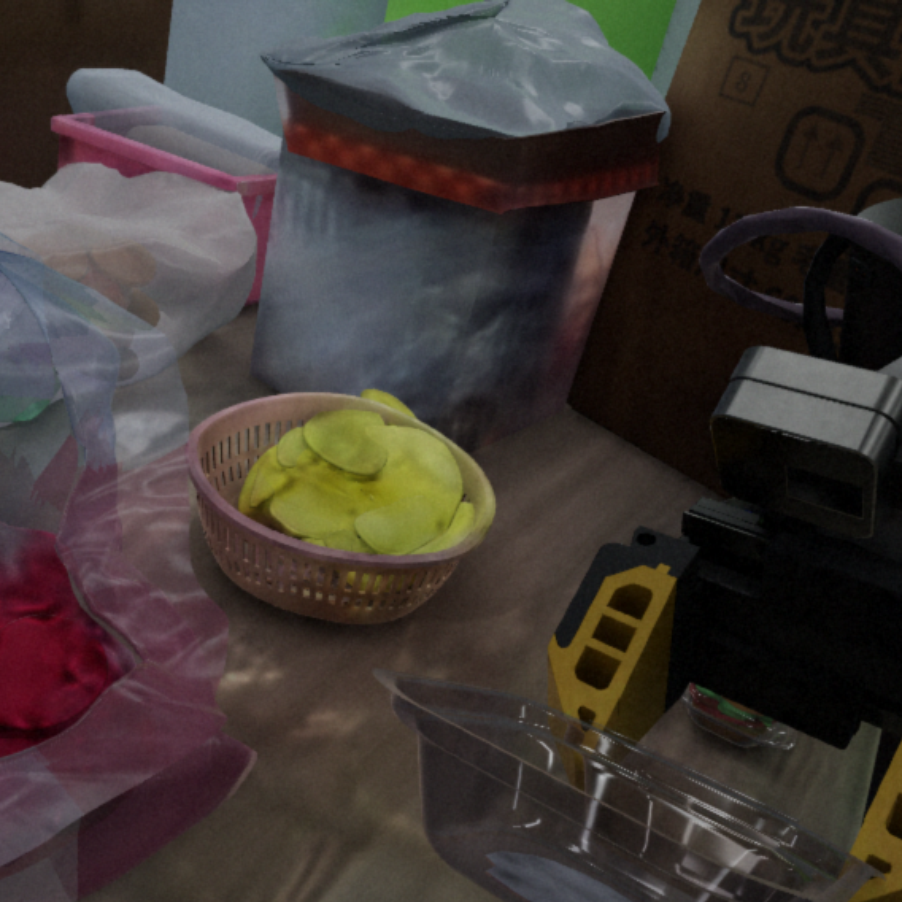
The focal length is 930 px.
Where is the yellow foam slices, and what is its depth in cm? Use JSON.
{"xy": [342, 432], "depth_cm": 68.8}
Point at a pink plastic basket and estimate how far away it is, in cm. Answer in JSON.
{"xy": [202, 439], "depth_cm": 62.9}
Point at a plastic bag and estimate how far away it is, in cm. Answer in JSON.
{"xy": [540, 83], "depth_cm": 74.9}
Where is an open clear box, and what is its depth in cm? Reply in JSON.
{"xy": [621, 844], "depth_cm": 12.7}
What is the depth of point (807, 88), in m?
0.77
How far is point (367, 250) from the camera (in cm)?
76.3
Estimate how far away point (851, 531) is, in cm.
24.0
